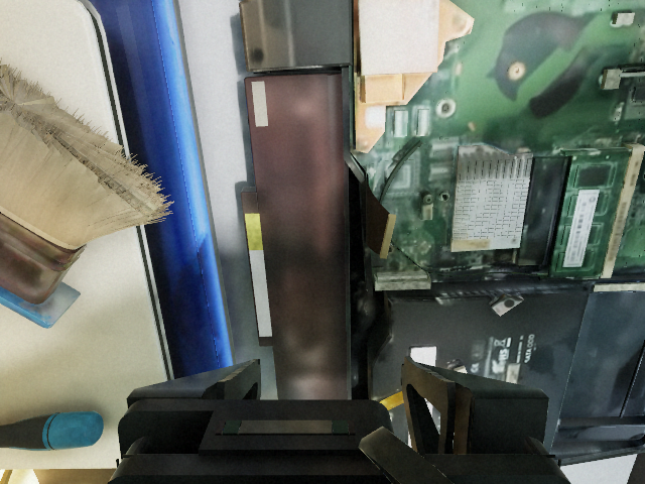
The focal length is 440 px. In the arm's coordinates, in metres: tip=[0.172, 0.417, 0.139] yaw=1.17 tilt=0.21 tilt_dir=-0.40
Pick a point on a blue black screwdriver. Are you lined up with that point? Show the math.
Blue black screwdriver: pixel (26, 433)
Where the gripper would land: (329, 311)
Gap right in the image ≈ -0.156 m
Gap up in the image ≈ -0.048 m
Image right, in the arm's axes = (cos(yaw), sin(yaw)) = (cos(1.17), sin(1.17)) = (0.390, 0.921)
Image up, in the arm's axes = (-sin(yaw), cos(yaw)) = (-0.921, 0.390)
Move = gap right · image right + gap up · image up = -0.156 · (0.390, 0.921) + (-0.048) · (-0.921, 0.390) = (-0.017, -0.162) m
New position = tip + move = (0.172, 0.417) + (-0.017, -0.162) = (0.155, 0.255) m
Distance to move = √((-0.017)² + (-0.162)²) = 0.163 m
Lined up (within 0.02 m)? 0.163 ≥ 0.02, so no
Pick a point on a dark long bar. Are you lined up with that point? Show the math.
Dark long bar: pixel (308, 172)
Where the gripper would land: (329, 311)
Gap right in the image ≈ -0.010 m
Gap up in the image ≈ 0.078 m
Image right, in the arm's axes = (cos(yaw), sin(yaw)) = (cos(1.17), sin(1.17)) = (0.390, 0.921)
Image up, in the arm's axes = (-sin(yaw), cos(yaw)) = (-0.921, 0.390)
Move = gap right · image right + gap up · image up = -0.010 · (0.390, 0.921) + 0.078 · (-0.921, 0.390) = (-0.076, 0.021) m
New position = tip + move = (0.172, 0.417) + (-0.076, 0.021) = (0.096, 0.438) m
Distance to move = √((-0.076)² + 0.021²) = 0.079 m
Lined up (within 0.02 m)? 0.079 ≥ 0.02, so no
